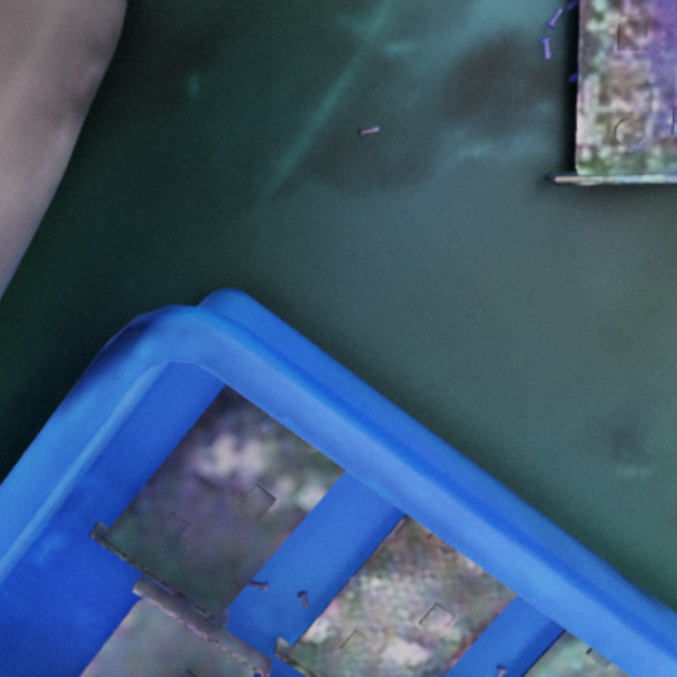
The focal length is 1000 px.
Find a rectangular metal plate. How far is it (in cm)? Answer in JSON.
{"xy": [209, 535], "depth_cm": 23.8}
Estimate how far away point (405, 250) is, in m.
0.233
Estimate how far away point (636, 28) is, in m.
0.211
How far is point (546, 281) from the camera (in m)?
0.234
